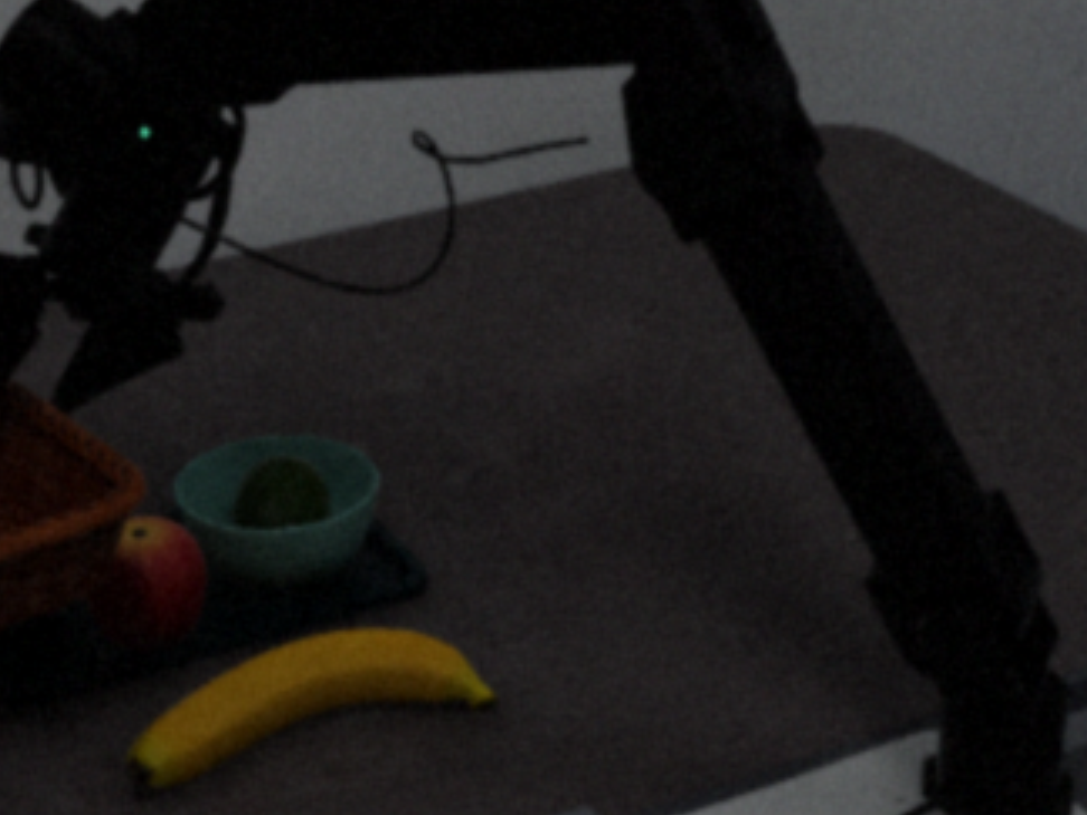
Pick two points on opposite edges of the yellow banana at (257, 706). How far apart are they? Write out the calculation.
Real span ≈ 18.4 cm
Endpoints: (141, 734), (466, 658)
Span in pixels = √((466 - 141)² + (734 - 658)²) = 334 px
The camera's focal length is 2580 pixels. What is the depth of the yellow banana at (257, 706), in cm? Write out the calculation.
Depth = focal length · real span / span in pixels = 2580 · 18.4 / 334 = 142.1 cm
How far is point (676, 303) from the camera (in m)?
1.84
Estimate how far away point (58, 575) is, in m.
1.28
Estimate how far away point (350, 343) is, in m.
1.81
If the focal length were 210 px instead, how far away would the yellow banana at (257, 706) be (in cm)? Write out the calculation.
Depth = focal length · real span / span in pixels = 210 · 18.4 / 334 = 11.6 cm
